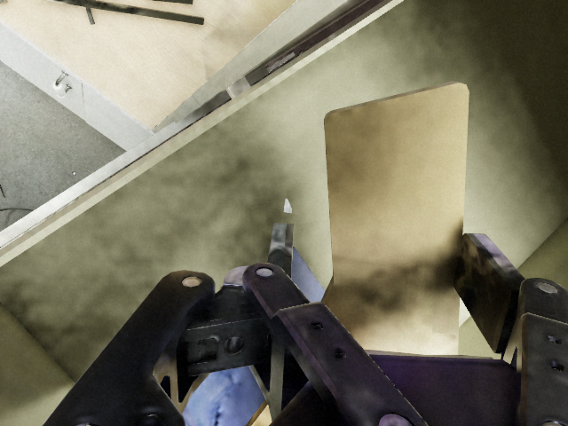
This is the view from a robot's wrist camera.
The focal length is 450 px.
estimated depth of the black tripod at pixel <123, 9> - 739 millimetres
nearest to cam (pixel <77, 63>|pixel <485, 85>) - pixel <485, 85>
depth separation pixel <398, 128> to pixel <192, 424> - 221 millimetres
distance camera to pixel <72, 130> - 1536 millimetres
